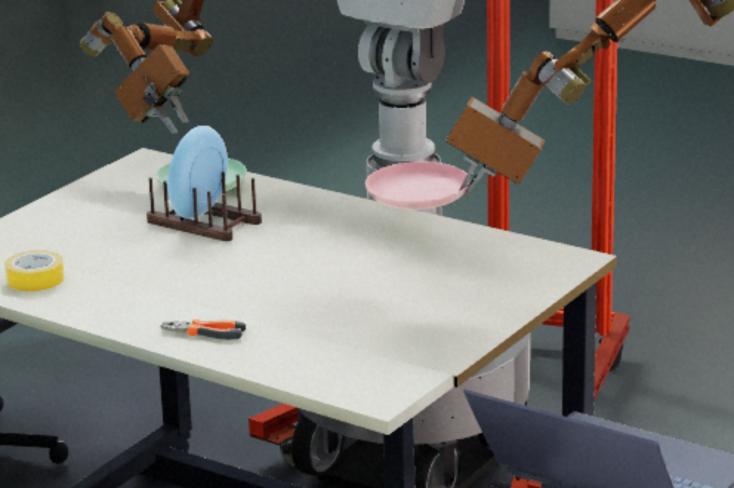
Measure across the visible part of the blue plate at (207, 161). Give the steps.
Actual size: about 19.3 cm
Edge pixels: (190, 218), (205, 125)
Apparent size = sqrt((205 - 190)^2 + (218 - 125)^2) = 94 px
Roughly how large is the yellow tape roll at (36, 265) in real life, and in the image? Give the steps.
Actual size: about 11.3 cm
Edge pixels: (4, 270), (63, 270)
Apparent size = 63 - 4 = 59 px
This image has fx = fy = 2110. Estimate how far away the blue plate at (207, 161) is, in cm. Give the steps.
Distance = focal length * actual size / apparent size = 2110 * 19.3 / 94 = 433.2 cm
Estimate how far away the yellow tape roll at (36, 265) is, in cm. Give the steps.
Distance = focal length * actual size / apparent size = 2110 * 11.3 / 59 = 404.1 cm
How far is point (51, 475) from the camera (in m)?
4.941
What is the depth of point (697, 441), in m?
4.986
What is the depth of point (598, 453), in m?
3.450
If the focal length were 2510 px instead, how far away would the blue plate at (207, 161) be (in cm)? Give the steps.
Distance = focal length * actual size / apparent size = 2510 * 19.3 / 94 = 515.4 cm
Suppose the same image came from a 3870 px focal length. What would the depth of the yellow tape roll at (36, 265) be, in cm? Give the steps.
Distance = focal length * actual size / apparent size = 3870 * 11.3 / 59 = 741.2 cm
